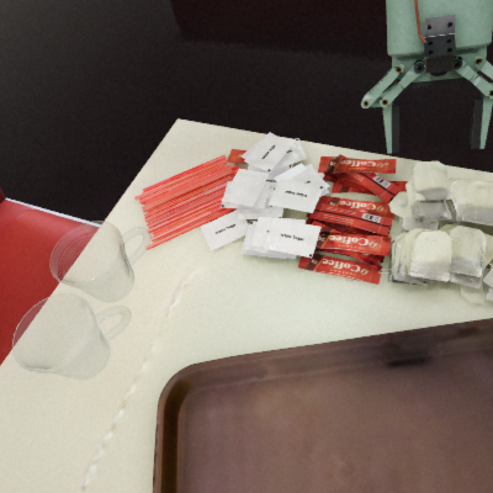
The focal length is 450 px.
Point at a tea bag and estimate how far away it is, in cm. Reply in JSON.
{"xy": [428, 178], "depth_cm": 53.0}
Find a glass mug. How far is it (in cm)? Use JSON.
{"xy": [52, 348], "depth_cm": 50.0}
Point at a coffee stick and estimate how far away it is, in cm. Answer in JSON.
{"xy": [353, 218], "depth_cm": 53.4}
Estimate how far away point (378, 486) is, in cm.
39.7
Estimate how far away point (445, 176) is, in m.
0.527
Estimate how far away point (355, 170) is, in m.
0.570
